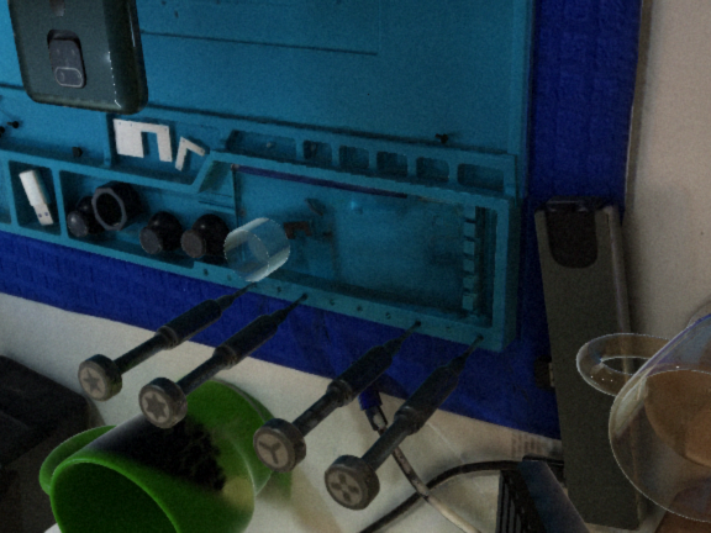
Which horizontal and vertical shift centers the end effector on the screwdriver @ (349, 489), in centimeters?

Right: 2.6 cm; down: 9.9 cm.

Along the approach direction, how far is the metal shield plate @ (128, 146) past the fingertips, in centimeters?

37.7 cm.

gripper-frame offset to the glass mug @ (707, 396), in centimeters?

Right: 15.3 cm; down: 6.8 cm; forward: 17.9 cm.

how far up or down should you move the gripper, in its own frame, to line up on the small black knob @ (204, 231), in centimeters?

Down: 5.5 cm.

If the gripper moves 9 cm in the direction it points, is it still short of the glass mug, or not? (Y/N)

Y.

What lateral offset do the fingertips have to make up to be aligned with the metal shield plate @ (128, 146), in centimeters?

Left: 7.9 cm.

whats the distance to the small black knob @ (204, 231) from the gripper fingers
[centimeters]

35.3 cm.

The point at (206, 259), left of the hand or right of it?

Left.

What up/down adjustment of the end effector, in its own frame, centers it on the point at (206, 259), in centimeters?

Down: 7.1 cm.

